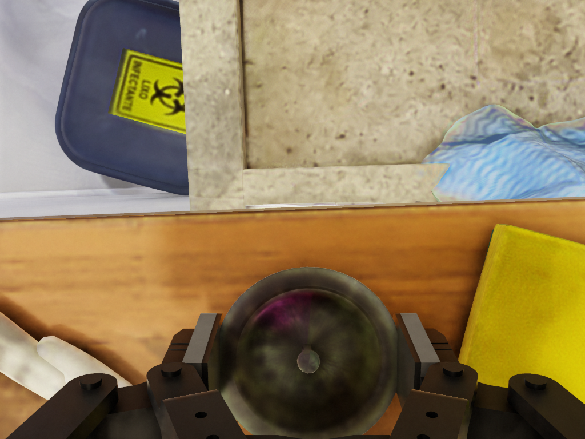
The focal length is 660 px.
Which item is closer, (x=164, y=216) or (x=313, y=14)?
(x=164, y=216)

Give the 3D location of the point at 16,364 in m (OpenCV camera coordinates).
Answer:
(-0.092, 0.048, 0.219)

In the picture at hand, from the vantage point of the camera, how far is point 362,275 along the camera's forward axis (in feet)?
0.76

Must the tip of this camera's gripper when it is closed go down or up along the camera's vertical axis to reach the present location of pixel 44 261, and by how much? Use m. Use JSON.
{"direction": "up", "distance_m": 0.024}

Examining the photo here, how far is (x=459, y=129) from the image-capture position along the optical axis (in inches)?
17.93

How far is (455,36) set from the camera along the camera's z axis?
455 mm

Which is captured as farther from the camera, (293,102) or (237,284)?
(293,102)

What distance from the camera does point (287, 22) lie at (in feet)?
1.50

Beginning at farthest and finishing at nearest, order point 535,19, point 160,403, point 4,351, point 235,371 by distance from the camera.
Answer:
point 535,19
point 4,351
point 235,371
point 160,403

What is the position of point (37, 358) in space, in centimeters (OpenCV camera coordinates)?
(-8.5, 4.6, 21.9)

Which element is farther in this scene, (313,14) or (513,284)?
(313,14)

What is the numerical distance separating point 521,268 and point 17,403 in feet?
0.59

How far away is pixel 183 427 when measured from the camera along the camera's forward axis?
128 millimetres

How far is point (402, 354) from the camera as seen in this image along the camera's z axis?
0.613ft

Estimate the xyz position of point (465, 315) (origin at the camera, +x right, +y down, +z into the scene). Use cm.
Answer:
(6.1, 3.4, 23.1)

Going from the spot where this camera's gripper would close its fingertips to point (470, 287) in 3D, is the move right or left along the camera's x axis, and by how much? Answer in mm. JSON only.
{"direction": "right", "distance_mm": 58}

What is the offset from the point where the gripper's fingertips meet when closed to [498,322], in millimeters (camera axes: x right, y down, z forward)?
(62, -6, 8)

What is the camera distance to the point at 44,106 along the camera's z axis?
1.31 metres

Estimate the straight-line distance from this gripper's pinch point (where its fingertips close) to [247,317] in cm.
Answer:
2.2

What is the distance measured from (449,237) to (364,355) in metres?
0.05

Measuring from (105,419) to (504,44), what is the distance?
39.5 cm

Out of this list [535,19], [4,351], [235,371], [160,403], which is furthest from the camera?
[535,19]

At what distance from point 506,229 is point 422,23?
282 millimetres

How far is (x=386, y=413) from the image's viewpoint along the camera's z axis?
232mm

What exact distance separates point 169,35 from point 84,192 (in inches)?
16.76

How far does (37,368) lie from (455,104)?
337 millimetres

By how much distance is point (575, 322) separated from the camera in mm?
212
